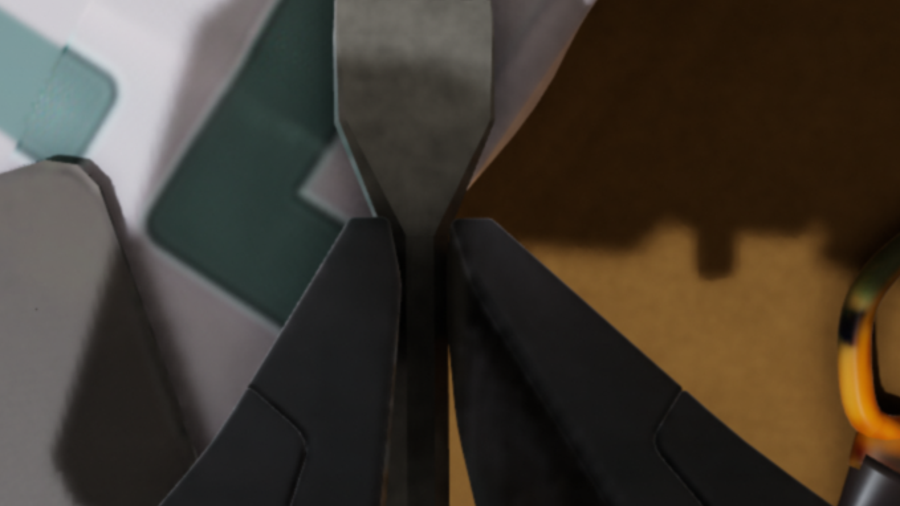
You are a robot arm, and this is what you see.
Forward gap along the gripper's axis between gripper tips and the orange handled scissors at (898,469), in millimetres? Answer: 52
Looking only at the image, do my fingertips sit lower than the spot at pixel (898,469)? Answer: no
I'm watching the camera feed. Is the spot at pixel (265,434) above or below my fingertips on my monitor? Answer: below
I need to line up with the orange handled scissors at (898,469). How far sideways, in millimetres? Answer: right: 99
